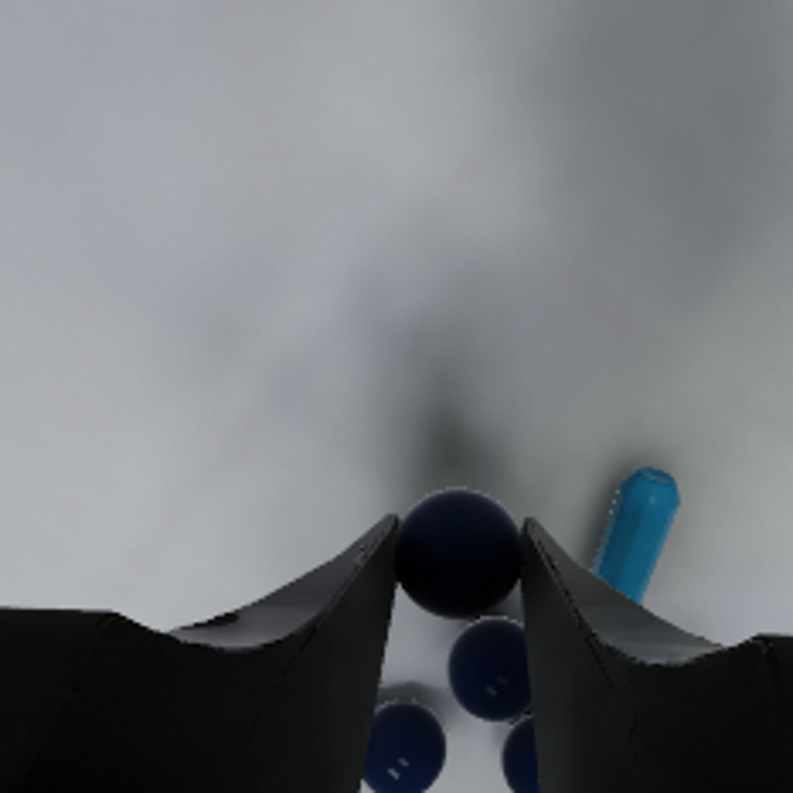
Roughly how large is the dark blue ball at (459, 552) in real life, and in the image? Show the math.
Physical size ~ 3.2 cm
Edge pixels: (459, 486), (459, 619)
Size in pixels = 619 - 486 = 133 px
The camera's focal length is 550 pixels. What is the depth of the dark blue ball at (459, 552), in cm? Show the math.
Depth = focal length * physical size / size in pixels = 550 * 3.2 / 133 = 13.2 cm
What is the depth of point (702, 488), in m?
0.175
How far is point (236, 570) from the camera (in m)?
0.189
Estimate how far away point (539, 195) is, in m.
0.137
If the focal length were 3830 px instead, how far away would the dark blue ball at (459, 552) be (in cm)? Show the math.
Depth = focal length * physical size / size in pixels = 3830 * 3.2 / 133 = 92.2 cm
